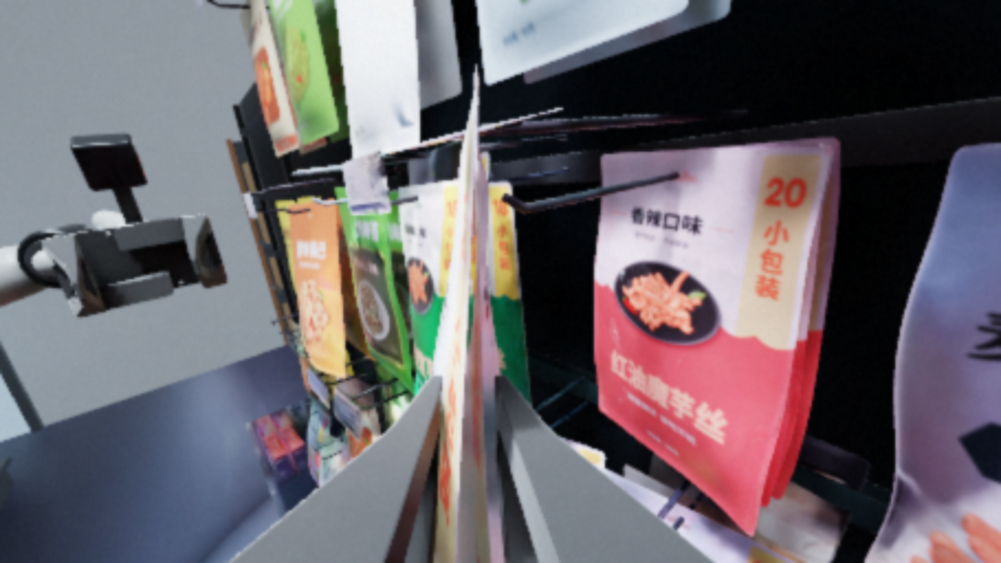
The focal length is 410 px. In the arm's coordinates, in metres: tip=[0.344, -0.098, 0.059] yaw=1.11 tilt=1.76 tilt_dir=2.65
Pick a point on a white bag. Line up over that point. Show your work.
White bag: pixel (370, 84)
Going straight down, the gripper lands at: (470, 403)
Gap right in the image ≈ -0.063 m
Gap up in the image ≈ 0.277 m
Image right, in the arm's axes = (cos(yaw), sin(yaw)) = (cos(1.11), sin(1.11)) = (0.445, 0.896)
Image up, in the arm's axes = (-sin(yaw), cos(yaw)) = (-0.896, 0.445)
Move = gap right × image right + gap up × image up = -0.063 × (0.445, 0.896) + 0.277 × (-0.896, 0.445) = (-0.276, 0.067) m
Target = tip + move = (0.344, -0.098) + (-0.276, 0.067) = (0.068, -0.031) m
Distance to move = √((-0.276)² + 0.067²) = 0.284 m
Lined up to begin with (within 0.02 m)? 0.284 ≥ 0.02, so no
